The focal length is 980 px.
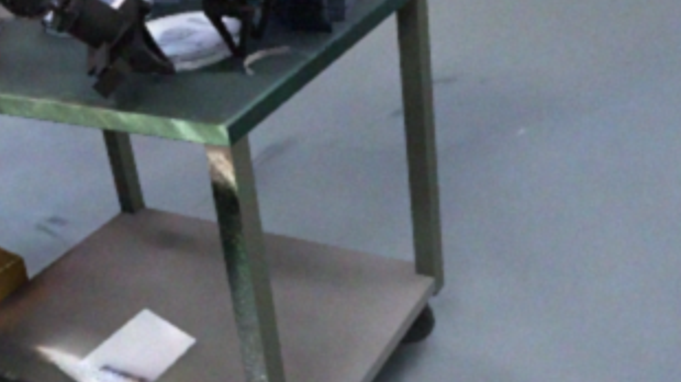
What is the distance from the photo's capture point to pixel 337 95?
2.973m

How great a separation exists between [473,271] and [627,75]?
1064 millimetres

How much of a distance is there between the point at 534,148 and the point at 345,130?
1.749ft

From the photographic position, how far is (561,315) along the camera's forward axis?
6.244 feet

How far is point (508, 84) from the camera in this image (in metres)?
2.890

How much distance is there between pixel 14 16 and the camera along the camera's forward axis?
3.814 feet

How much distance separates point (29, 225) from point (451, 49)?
146.2cm

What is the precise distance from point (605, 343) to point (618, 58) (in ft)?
4.500

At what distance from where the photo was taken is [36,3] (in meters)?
1.120

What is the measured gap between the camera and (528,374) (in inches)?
69.34

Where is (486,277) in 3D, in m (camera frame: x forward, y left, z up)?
(2.041, -0.302, -0.181)

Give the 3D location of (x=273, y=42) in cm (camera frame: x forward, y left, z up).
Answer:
(134.3, 9.2, 20.3)

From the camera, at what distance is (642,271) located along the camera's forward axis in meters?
2.001

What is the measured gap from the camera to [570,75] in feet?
9.488
